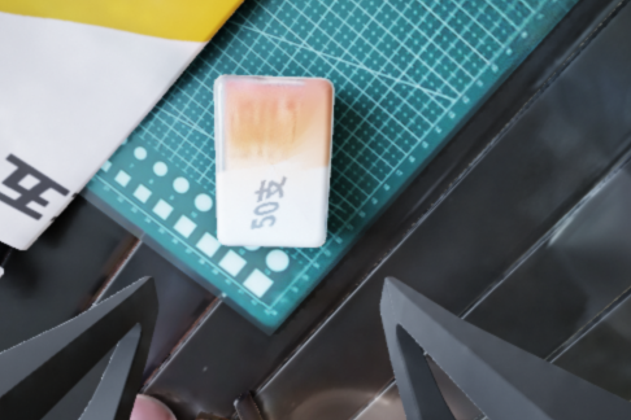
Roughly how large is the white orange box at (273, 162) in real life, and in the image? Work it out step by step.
Actual size ≈ 7.7 cm
Edge pixels: (273, 76), (273, 245)
Apparent size = 245 - 76 = 169 px
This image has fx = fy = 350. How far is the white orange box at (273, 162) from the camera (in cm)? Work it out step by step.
Depth = focal length × actual size / apparent size = 350 × 7.7 / 169 = 15.9 cm
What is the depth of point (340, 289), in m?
0.201
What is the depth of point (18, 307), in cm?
21.7
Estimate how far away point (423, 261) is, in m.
0.195
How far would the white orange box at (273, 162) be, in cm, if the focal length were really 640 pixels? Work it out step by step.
Depth = focal length × actual size / apparent size = 640 × 7.7 / 169 = 29.2 cm
